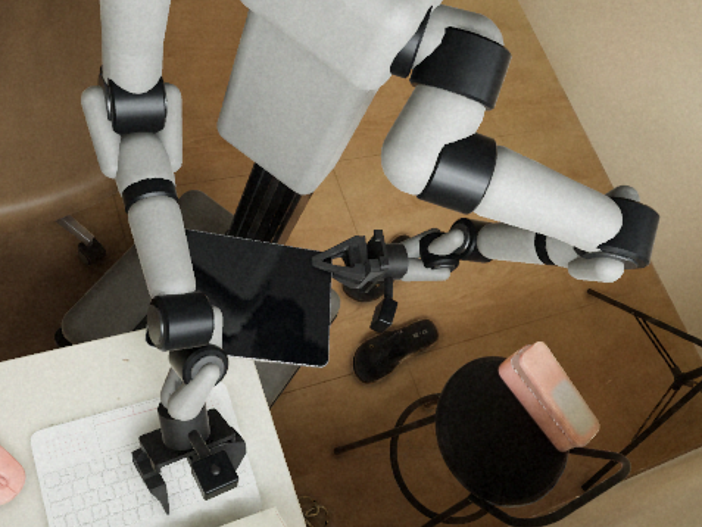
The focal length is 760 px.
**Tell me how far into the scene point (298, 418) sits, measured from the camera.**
1.88 metres

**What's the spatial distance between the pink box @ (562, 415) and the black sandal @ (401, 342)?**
0.66 metres

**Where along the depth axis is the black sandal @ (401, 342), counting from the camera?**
2.03 metres

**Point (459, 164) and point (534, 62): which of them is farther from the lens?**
point (534, 62)

